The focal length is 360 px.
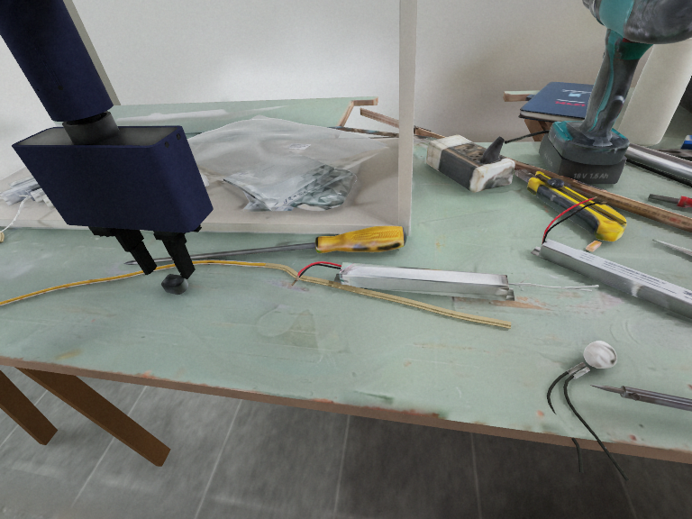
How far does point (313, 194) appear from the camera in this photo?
512 mm

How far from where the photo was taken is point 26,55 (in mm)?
254

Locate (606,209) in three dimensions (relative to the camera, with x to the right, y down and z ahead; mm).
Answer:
(322, -62, 448)

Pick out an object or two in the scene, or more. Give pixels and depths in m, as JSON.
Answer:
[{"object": "yellow screwdriver", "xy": [367, 240], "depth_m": 0.432}, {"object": "small rounded block", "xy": [172, 286], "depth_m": 0.414}, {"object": "clear plastic bag", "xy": [335, 184], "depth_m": 0.528}, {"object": "long silver power supply", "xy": [560, 257], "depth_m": 0.398}]

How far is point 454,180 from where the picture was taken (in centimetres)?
56.2

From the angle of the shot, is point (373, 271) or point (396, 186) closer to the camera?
point (373, 271)

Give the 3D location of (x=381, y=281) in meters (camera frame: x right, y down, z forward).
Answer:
(0.038, 0.024, 0.392)

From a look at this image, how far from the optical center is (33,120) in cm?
74.4

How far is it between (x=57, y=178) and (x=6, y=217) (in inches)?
14.57

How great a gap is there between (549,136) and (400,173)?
0.309 m

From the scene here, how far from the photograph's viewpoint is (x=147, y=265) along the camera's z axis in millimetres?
411

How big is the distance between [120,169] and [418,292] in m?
0.302

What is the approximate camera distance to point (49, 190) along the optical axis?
338mm

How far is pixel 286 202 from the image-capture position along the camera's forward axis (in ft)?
1.658

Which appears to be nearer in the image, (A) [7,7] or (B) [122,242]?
(A) [7,7]

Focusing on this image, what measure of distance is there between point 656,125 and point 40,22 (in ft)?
2.541

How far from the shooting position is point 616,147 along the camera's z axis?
47.9 cm

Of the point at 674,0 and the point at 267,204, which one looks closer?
the point at 674,0
